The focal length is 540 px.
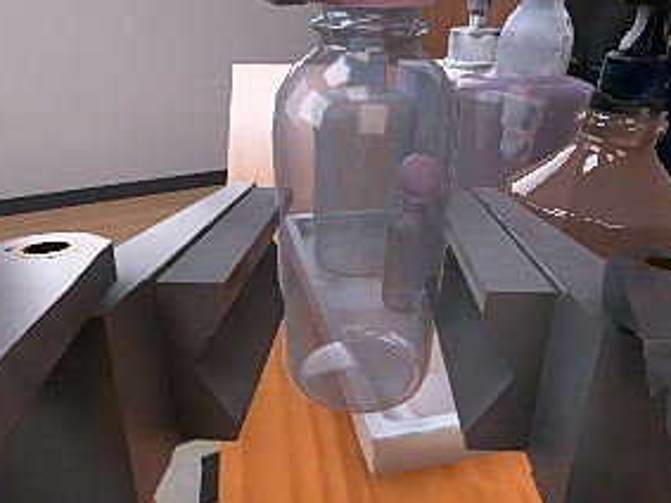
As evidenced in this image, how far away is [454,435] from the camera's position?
0.230 meters

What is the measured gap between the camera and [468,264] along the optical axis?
0.068m

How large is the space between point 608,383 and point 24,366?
0.149 ft

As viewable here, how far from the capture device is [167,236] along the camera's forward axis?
0.239 ft

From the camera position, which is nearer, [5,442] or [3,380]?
[3,380]

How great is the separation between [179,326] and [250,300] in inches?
1.06

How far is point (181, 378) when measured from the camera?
6.2 centimetres

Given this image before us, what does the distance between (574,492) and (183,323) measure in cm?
4.5

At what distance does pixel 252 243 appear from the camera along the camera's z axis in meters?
0.073

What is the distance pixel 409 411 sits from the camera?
0.835 feet

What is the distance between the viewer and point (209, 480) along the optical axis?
44.22 inches

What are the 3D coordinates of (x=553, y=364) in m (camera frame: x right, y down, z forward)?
(0.023, 0.012, 0.056)

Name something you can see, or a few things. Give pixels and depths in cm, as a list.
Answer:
- clear bottle (375, 122): 7.9 cm

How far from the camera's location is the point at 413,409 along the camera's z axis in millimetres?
256

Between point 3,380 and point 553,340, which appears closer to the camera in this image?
point 3,380

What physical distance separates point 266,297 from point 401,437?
0.153 metres

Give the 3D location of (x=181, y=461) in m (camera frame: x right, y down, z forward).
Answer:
(-0.352, 0.484, 1.172)
